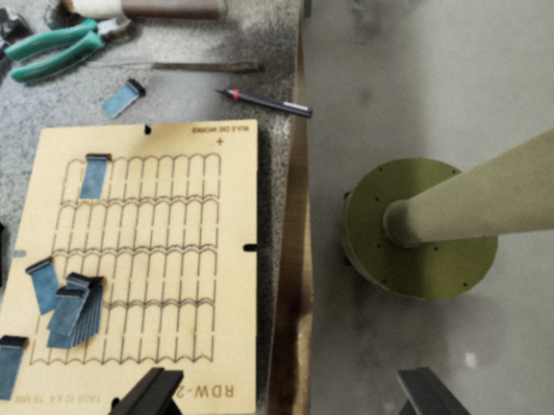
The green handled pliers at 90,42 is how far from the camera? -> 31.0 centimeters
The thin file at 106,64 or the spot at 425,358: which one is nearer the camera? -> the thin file at 106,64
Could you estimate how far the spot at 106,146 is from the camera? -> 27.1 centimeters
